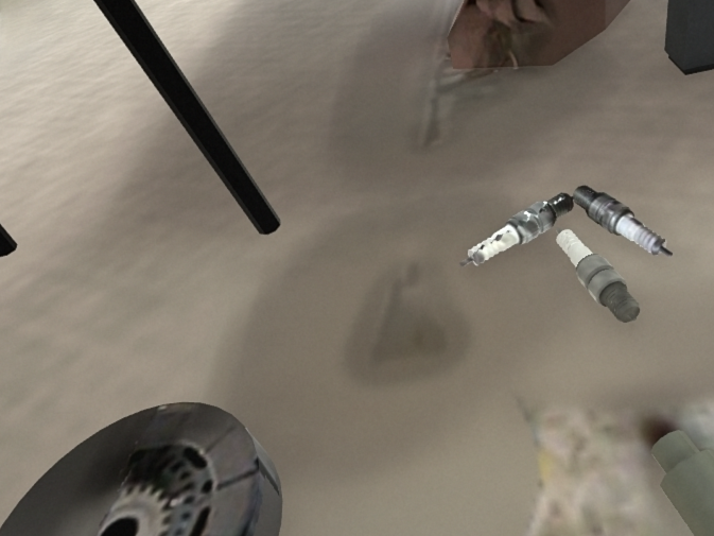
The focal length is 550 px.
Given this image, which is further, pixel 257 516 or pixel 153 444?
pixel 153 444

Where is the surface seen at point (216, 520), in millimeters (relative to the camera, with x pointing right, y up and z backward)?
(-53, -100, -235)

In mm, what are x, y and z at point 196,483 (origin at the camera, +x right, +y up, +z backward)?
(-65, -91, -251)

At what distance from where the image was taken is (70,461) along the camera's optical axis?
0.28 m

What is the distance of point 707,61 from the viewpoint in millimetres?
402

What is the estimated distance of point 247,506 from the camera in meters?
0.23

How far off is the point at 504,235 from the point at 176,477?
0.674 ft

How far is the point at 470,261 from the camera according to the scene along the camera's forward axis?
318 millimetres

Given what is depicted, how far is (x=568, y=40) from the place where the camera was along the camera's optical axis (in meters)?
0.48

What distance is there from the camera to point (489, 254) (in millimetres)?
317

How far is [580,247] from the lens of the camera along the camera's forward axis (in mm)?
289

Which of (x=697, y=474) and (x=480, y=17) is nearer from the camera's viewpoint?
(x=697, y=474)

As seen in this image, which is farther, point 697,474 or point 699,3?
point 699,3

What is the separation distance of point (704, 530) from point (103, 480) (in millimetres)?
248

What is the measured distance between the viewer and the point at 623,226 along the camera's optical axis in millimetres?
294

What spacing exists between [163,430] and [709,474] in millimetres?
235

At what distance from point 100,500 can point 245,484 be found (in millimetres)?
66
